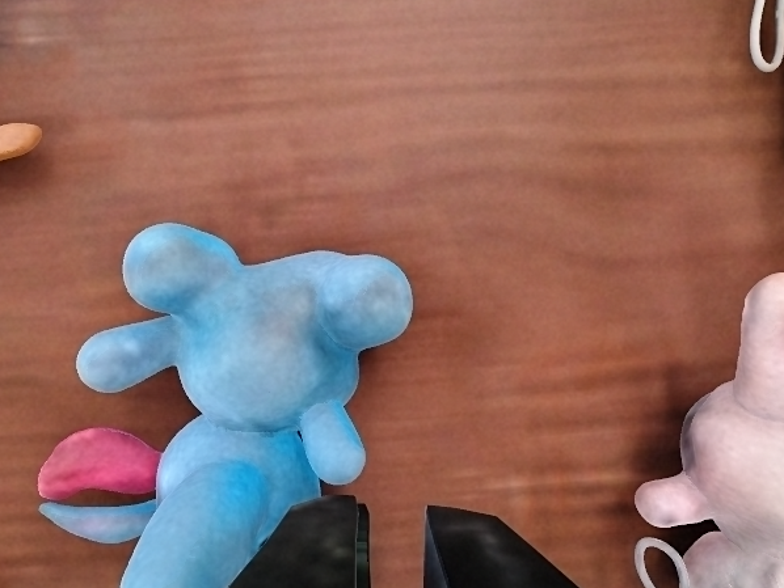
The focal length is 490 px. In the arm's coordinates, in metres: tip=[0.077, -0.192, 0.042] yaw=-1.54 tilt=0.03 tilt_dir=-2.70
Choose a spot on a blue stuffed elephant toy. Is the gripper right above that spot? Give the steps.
Blue stuffed elephant toy: pixel (279, 384)
Spot straight below the gripper: (381, 467)
Offset right in the image ~ -0.020 m
Offset up in the image ~ 0.028 m
Image right, in the arm's axes = (cos(yaw), sin(yaw)) = (cos(-1.54), sin(-1.54)) = (0.031, -1.000)
Image up, in the arm's axes = (-sin(yaw), cos(yaw)) = (1.000, 0.031)
Move = offset right * image right + offset up * image up = -0.020 * (0.031, -1.000) + 0.028 * (1.000, 0.031) = (0.027, 0.021) m
Goal = tip + move = (0.077, -0.192) + (0.027, 0.021) = (0.104, -0.171) m
Distance to move = sqrt(0.027**2 + 0.021**2) = 0.034 m
Lined up (within 0.02 m)? 0.034 >= 0.02, so no
